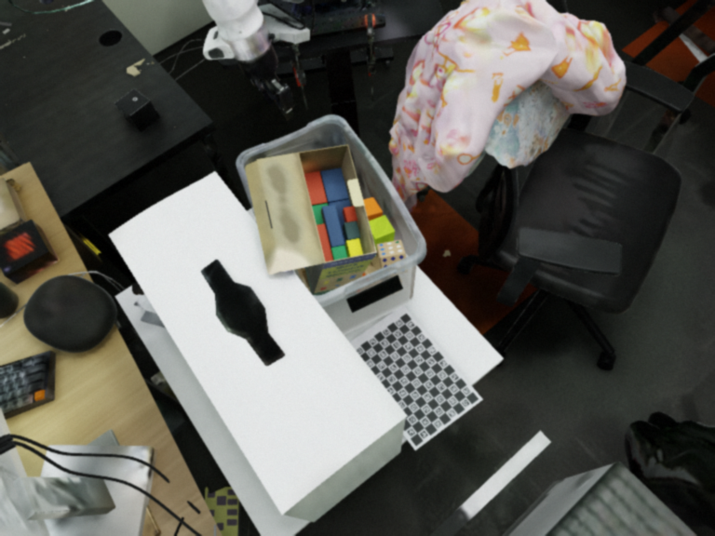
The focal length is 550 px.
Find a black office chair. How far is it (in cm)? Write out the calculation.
Pixel: (589, 221)
Endpoints: (481, 216), (644, 280)
Size in pixels = √((644 − 481)² + (280 − 216)²) = 175 px
Actual size ≈ 46.8 cm
Distance = focal length × actual size ÷ size in pixels = 550 × 46.8 ÷ 175 = 147.1 cm
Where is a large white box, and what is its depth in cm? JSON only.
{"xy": [283, 431], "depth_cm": 84.5}
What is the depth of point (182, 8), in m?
2.694
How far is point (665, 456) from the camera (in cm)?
133.6
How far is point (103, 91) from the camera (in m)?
1.670
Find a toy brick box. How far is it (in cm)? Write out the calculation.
Pixel: (283, 172)
Endpoints: (258, 233), (365, 210)
Size in pixels = √((365 − 258)² + (233 − 210)²) = 109 px
Actual size ≈ 20.2 cm
Distance = focal length × actual size ÷ size in pixels = 550 × 20.2 ÷ 109 = 101.9 cm
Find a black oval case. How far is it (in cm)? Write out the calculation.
Pixel: (87, 311)
Endpoints: (34, 292), (106, 335)
Size in pixels = √((106 − 34)² + (335 − 292)²) = 84 px
Actual size ≈ 20.2 cm
Distance = focal length × actual size ÷ size in pixels = 550 × 20.2 ÷ 84 = 132.3 cm
